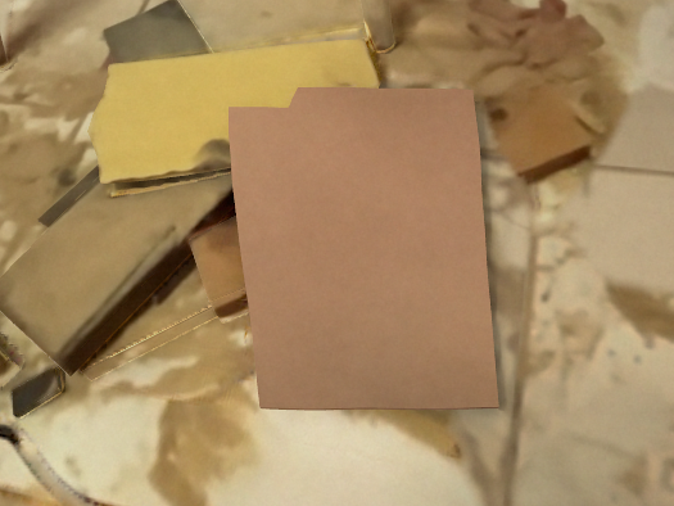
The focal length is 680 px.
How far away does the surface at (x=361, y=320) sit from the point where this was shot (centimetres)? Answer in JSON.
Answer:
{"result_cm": 48.5}
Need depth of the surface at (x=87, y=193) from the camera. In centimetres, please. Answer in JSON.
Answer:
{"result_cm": 58.4}
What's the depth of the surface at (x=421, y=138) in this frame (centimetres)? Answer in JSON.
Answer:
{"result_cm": 57.5}
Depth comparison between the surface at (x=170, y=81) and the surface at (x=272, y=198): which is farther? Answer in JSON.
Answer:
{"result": "surface at (x=170, y=81)"}
